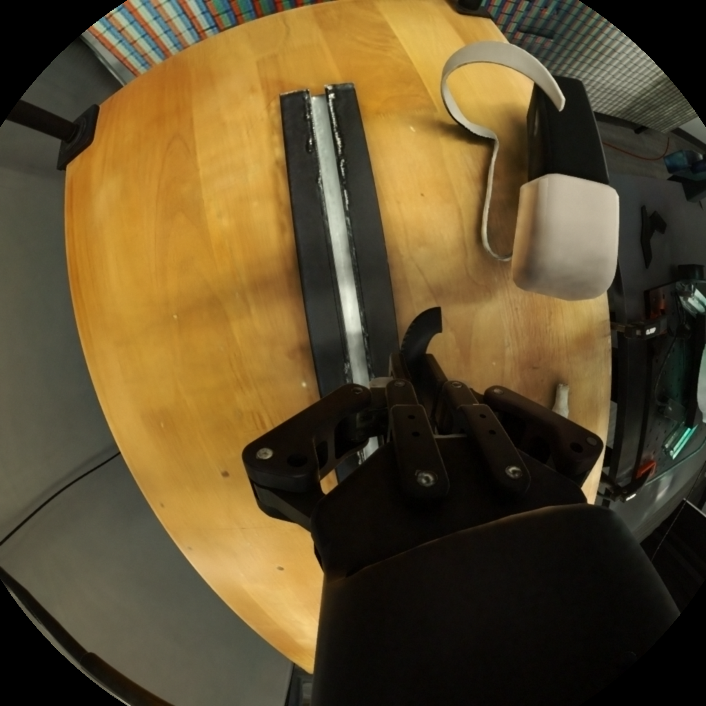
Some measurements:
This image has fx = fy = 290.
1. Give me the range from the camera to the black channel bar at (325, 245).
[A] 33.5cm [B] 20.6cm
B
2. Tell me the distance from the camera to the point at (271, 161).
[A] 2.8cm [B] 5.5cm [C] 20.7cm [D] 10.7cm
C
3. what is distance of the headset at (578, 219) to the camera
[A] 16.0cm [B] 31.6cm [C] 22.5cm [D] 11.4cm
D
